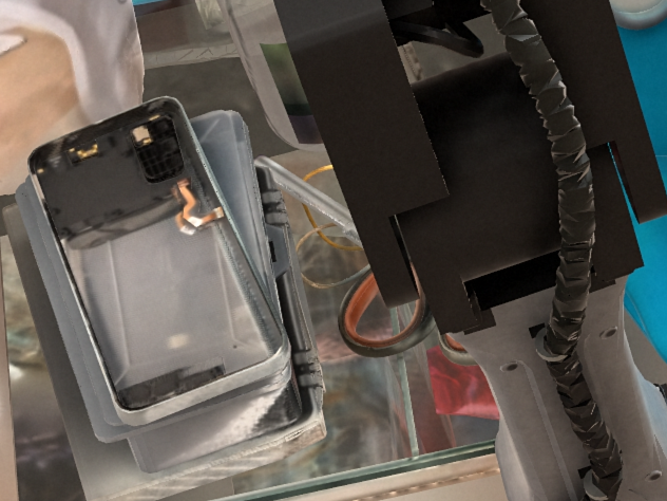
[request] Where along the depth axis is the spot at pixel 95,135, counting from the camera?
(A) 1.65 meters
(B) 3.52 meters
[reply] (A)
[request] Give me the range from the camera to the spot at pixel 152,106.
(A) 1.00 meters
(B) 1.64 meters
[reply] (B)
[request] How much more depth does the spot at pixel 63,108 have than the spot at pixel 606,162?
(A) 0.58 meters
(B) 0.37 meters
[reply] (A)
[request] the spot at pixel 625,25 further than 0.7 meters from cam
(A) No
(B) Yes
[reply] (B)
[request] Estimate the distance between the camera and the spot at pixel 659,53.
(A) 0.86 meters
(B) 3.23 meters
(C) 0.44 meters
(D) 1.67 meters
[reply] (D)
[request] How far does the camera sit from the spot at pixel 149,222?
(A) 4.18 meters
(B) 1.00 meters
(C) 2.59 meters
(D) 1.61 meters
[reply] (D)
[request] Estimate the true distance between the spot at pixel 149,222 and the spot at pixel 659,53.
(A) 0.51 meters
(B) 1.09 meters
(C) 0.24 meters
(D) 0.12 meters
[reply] (C)
